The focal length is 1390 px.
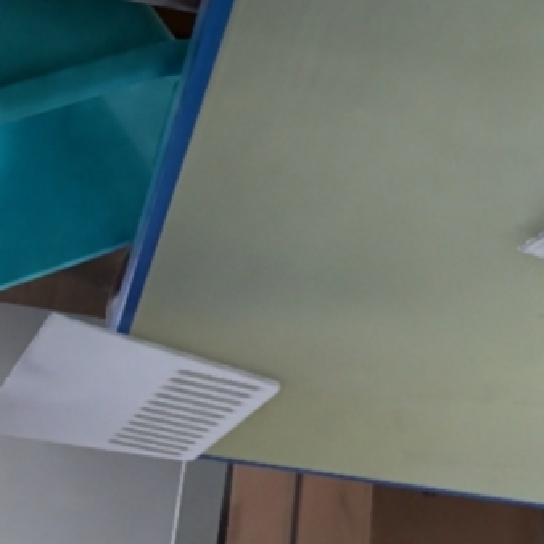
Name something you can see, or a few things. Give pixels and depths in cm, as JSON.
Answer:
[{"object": "white slotted panel", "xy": [137, 401], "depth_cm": 70.2}]

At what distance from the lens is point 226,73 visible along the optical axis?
0.434 metres

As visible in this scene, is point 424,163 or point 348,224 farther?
point 348,224

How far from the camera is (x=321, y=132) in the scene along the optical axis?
0.460m

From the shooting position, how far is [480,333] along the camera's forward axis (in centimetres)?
59.7

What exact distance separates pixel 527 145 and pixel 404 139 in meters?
0.040

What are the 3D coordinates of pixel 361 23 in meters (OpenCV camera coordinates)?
(0.026, -0.072, 0.404)

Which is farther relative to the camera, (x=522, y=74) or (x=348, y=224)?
(x=348, y=224)

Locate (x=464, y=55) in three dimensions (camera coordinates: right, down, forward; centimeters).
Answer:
(5.7, -6.4, 41.4)

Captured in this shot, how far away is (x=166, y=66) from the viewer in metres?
0.469

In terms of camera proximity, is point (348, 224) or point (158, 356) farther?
point (158, 356)

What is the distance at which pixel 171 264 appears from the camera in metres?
0.561

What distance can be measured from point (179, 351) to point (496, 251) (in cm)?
17.8

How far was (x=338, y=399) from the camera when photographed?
684 mm

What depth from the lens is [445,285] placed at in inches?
21.91

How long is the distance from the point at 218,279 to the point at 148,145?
0.061 m

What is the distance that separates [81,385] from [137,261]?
5.82 inches

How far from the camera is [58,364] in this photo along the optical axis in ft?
2.187
